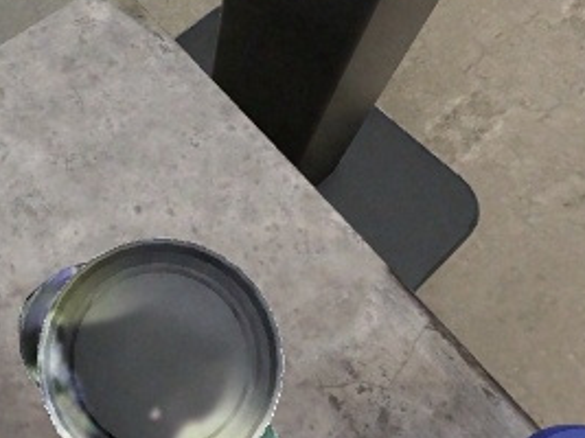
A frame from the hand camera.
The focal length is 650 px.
[request] Of the two, the surface at (x=161, y=274) and the surface at (x=310, y=40), which is closest to the camera?
[reply] the surface at (x=161, y=274)
[request] In the actual world, the surface at (x=406, y=204) is how far from the small can at (x=125, y=327)?
[reply] 95.7 cm
[request] How far is the surface at (x=310, y=40) to the surface at (x=60, y=312)?
[reply] 49.1 cm
[request] What is the distance between the surface at (x=115, y=305) and the surface at (x=161, y=274), measured point to point?
[reply] 1.2 cm
[request] depth from camera for the surface at (x=231, y=305)
[reply] 14.3 cm
[request] Need depth of the small can at (x=125, y=327) from the camera.
[reply] 13.6 cm
[request] Which is the more distant of the surface at (x=406, y=204) and the surface at (x=60, y=312)?
[reply] the surface at (x=406, y=204)
[request] If I'm looking through this camera, how far away is the surface at (x=115, y=305)?
[reply] 13.7 cm
